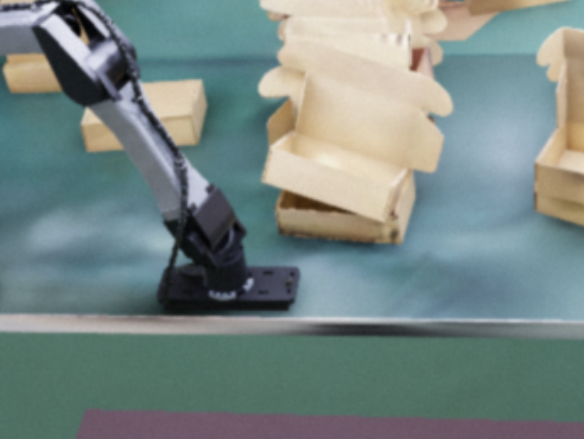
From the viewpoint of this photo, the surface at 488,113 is 221 cm away.
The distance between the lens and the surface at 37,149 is 229 cm.
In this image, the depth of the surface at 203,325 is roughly 193 cm.
